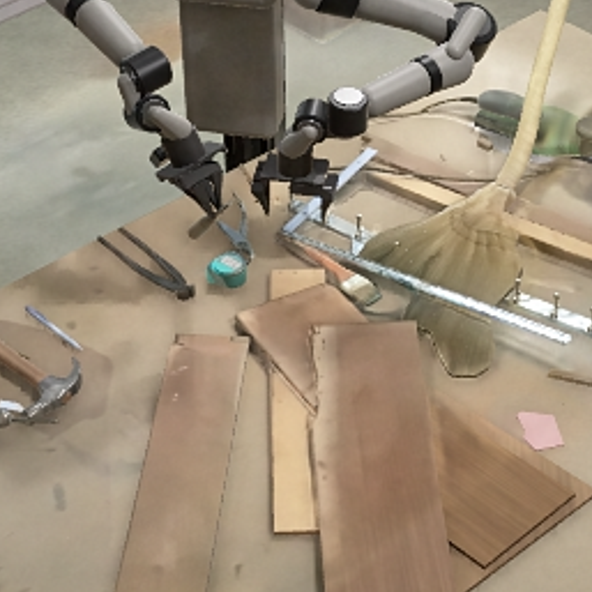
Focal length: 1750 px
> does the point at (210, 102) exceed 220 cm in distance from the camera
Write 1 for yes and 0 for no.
1
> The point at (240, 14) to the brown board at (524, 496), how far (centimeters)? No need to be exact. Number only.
101
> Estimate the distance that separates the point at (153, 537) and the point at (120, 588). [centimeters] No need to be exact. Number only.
10
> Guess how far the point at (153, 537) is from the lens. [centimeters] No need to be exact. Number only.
241
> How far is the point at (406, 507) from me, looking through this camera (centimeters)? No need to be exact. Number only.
243
